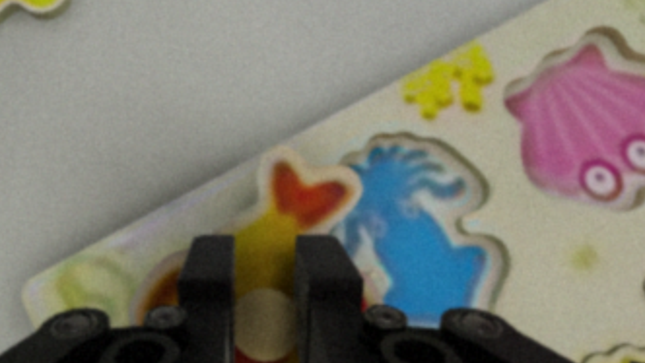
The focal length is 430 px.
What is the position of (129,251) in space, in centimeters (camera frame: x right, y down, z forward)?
(-5.5, 1.9, 11.1)

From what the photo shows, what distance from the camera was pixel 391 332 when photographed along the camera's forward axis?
0.050 metres

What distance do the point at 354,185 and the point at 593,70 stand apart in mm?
112

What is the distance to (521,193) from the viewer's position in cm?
14.1

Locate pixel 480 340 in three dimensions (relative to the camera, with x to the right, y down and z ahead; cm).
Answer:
(1.6, 1.7, 4.9)

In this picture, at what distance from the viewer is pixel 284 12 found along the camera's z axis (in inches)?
5.97

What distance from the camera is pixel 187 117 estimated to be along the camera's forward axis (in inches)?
5.31

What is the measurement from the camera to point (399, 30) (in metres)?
0.158

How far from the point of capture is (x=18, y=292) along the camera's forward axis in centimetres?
11.1

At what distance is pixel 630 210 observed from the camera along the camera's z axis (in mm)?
146

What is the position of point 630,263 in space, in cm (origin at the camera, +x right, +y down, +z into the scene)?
(8.4, 2.4, 14.1)

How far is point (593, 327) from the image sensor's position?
134 mm

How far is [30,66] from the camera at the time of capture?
129 mm

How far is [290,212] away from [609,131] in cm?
11.9
